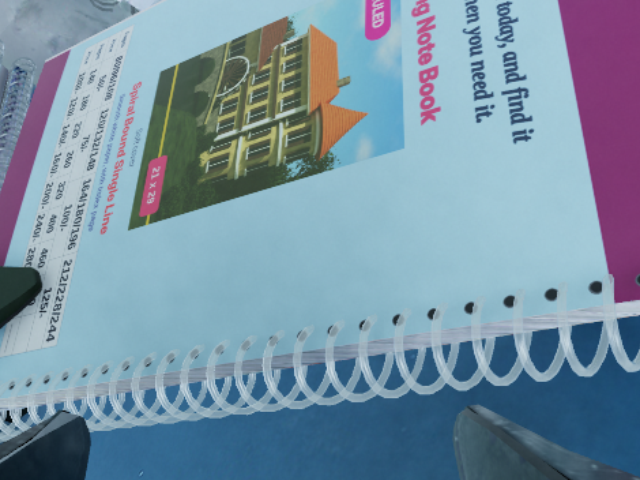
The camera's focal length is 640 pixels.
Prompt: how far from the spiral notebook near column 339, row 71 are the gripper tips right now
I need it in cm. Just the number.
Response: 14.7

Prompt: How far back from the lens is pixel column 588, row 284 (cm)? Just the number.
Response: 16.2

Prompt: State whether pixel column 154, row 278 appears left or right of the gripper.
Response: left

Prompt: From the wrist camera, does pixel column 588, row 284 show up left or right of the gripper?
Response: right

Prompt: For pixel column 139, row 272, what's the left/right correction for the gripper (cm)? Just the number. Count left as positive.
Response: 5.1

